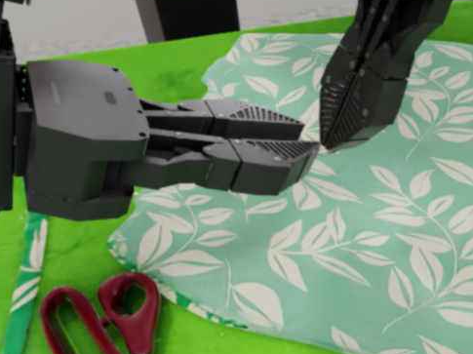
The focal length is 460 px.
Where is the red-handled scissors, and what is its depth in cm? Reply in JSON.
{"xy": [137, 329], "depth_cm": 32.1}
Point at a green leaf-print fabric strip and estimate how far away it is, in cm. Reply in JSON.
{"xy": [13, 339], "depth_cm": 32.9}
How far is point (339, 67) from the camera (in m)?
0.34
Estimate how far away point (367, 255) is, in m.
0.36
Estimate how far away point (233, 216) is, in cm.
39.4
